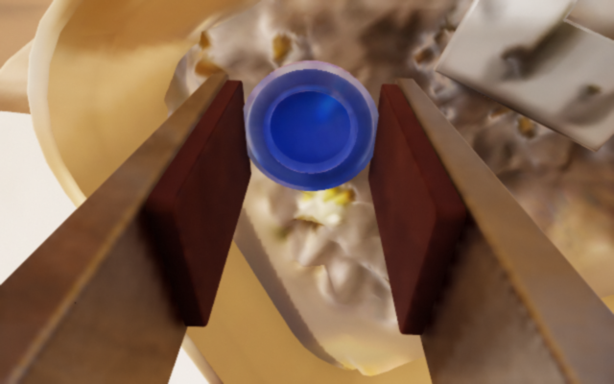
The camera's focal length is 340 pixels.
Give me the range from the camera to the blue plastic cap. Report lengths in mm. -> About 74 mm.
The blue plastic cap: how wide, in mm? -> About 29 mm.
